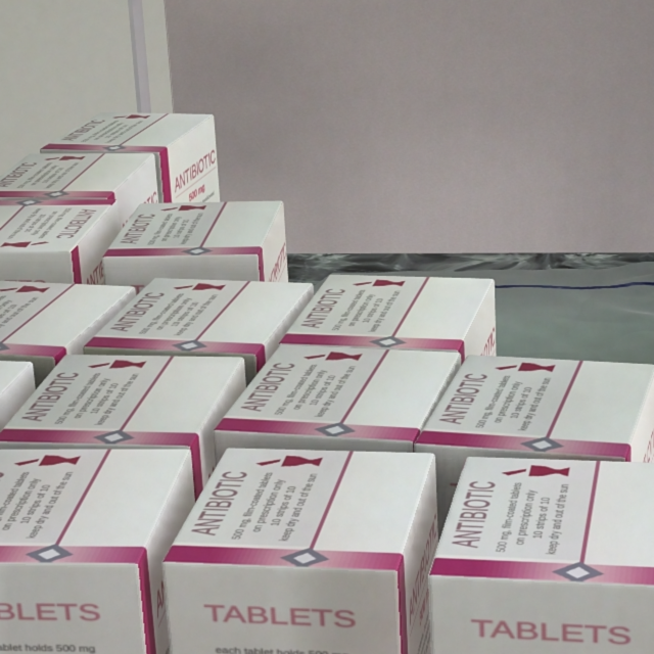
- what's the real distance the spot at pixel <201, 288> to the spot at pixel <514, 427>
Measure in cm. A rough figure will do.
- 16 centimetres
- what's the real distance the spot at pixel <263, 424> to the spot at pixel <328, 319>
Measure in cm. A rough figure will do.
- 9 centimetres
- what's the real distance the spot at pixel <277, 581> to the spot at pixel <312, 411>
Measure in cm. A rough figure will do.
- 10 centimetres
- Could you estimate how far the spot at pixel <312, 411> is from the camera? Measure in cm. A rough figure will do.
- 54 centimetres
